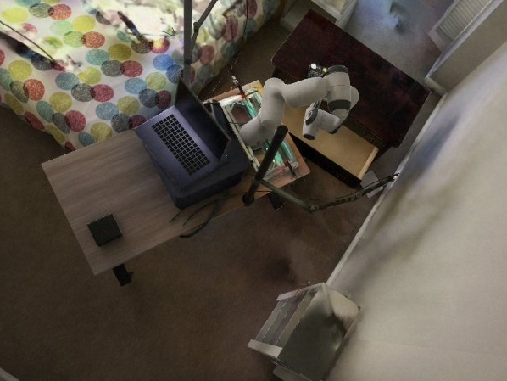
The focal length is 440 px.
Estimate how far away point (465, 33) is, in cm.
341.2
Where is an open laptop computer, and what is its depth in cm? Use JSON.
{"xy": [192, 147], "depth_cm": 206.5}
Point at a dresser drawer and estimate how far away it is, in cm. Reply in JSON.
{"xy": [358, 130], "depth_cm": 270.4}
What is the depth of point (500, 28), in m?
2.968
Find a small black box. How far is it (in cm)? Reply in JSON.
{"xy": [105, 231], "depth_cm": 206.4}
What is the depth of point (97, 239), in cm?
204.6
